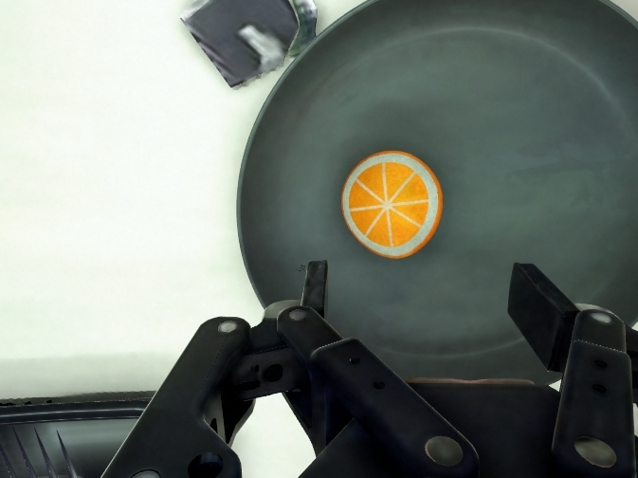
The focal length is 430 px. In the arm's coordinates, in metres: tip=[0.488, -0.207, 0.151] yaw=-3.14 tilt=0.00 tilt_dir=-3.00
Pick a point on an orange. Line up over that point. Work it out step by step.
Orange: at (386, 202)
Spot straight below the gripper: (397, 228)
Error right in the picture ≈ -0.006 m
Error up in the picture ≈ 0.013 m
Picture right, in the arm's axes = (cos(yaw), sin(yaw)) = (cos(-3.14), sin(-3.14)) = (-1.000, -0.002)
Picture up, in the arm's axes = (-sin(yaw), cos(yaw)) = (0.002, -1.000)
Move = error right × picture right + error up × picture up = -0.006 × (-1.000, -0.002) + 0.013 × (0.002, -1.000) = (0.006, -0.013) m
Target = tip + move = (0.488, -0.207) + (0.006, -0.013) = (0.494, -0.220) m
Distance to move = √(0.006² + (-0.013)²) = 0.014 m
Lined up before the move (within 0.02 m)? 0.014 < 0.02, so yes
